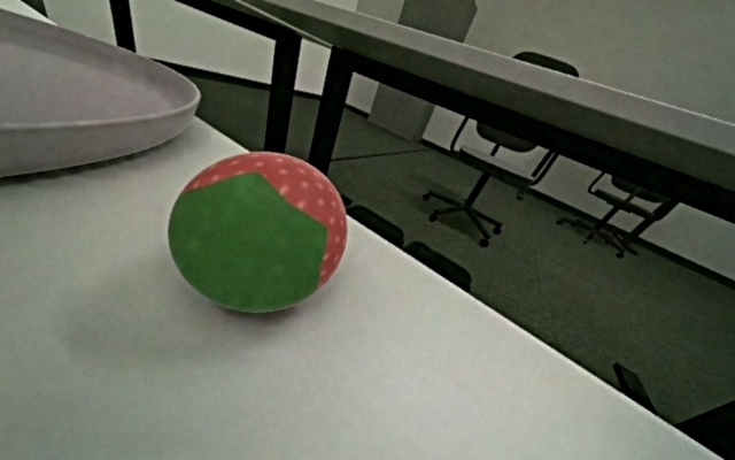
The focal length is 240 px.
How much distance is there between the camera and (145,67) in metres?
0.211

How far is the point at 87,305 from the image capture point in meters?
0.063

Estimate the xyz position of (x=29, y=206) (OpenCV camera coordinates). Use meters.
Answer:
(-0.114, -0.008, 0.081)

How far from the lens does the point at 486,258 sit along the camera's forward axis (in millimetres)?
1470

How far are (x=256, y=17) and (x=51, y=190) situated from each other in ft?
4.220

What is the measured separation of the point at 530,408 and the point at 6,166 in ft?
0.635

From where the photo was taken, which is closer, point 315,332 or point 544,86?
point 315,332

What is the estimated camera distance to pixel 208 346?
65 millimetres

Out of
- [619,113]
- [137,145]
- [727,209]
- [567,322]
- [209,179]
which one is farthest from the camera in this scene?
[567,322]

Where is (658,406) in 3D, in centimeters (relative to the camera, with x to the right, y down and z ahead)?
(111.1, 67.3, 92.1)

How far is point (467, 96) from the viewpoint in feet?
2.268

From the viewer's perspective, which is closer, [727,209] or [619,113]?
[619,113]

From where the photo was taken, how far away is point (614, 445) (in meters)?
0.080

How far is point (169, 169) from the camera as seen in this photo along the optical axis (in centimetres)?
12.5

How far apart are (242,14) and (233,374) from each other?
1.436m

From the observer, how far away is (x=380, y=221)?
1.084 meters

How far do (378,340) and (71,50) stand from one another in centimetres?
34.2
